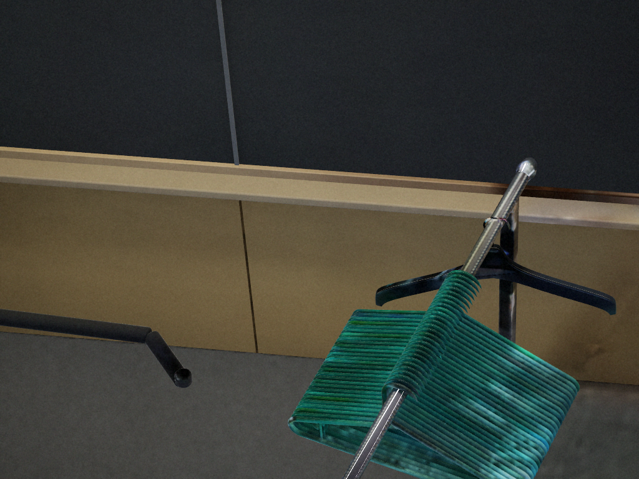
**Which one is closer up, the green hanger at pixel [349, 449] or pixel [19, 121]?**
I'd say the green hanger at pixel [349, 449].

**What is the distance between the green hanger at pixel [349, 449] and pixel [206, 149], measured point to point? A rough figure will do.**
~5 feet

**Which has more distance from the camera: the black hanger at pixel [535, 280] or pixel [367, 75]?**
pixel [367, 75]

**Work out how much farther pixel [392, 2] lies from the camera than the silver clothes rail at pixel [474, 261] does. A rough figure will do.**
3 feet farther.

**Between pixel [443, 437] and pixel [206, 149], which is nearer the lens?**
Closer: pixel [443, 437]

